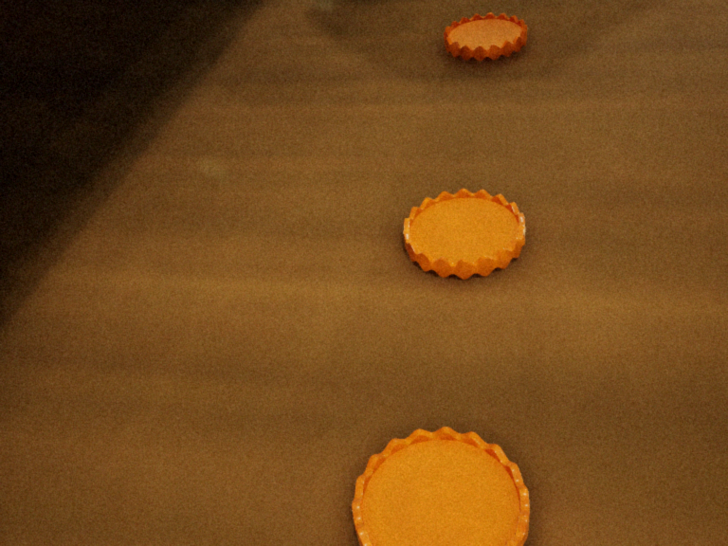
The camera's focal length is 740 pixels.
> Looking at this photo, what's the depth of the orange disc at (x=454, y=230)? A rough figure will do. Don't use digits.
twenty centimetres
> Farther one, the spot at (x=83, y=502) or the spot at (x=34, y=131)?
the spot at (x=34, y=131)
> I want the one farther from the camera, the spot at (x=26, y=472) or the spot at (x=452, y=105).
the spot at (x=452, y=105)
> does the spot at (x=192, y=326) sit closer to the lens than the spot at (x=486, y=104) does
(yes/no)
yes
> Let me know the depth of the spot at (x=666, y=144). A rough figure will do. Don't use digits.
twenty-two centimetres
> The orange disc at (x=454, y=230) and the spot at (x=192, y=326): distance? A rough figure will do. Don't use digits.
seven centimetres
